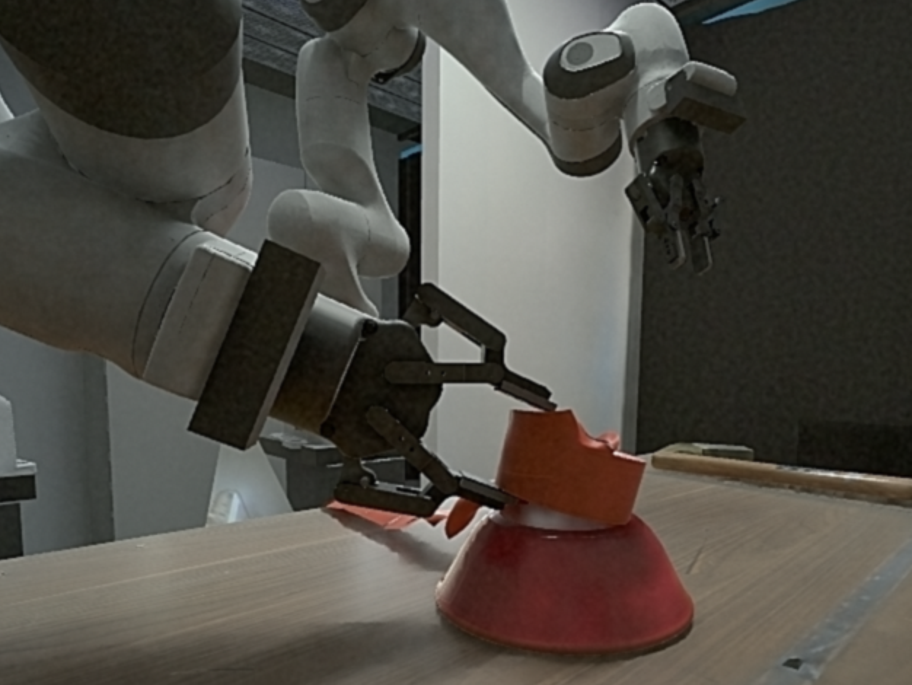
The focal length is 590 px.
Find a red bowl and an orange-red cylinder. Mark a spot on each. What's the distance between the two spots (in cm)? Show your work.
Red bowl: pixel (558, 601), depth ≈ 31.3 cm
Orange-red cylinder: pixel (609, 487), depth ≈ 33.5 cm
Offset in the image plane ≈ 6.6 cm
Depth offset = 33.5 - 31.3 = 2.2 cm
Total distance = √(offset in the image plane² + depth offset²) = √(6.6² + 2.2²) = 7.0 cm
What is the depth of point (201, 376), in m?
0.25
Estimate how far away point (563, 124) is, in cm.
74.8
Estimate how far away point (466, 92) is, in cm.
168.8
